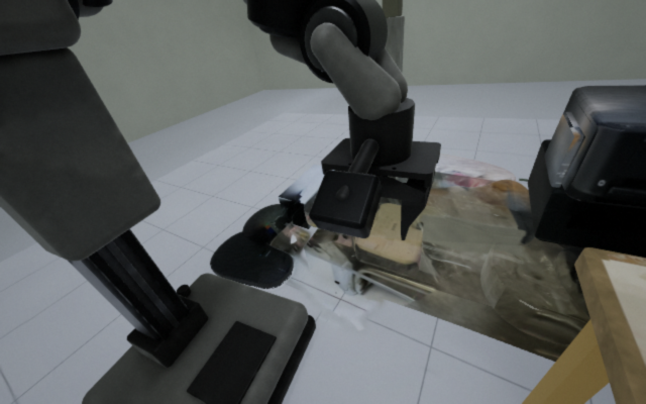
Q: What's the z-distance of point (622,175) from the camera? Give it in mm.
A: Point (622,175) sits about 518 millimetres away.
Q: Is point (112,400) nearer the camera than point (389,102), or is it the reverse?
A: point (389,102)
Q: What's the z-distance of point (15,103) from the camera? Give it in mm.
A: Estimated at 317 millimetres.
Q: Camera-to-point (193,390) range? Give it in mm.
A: I'd estimate 645 millimetres.
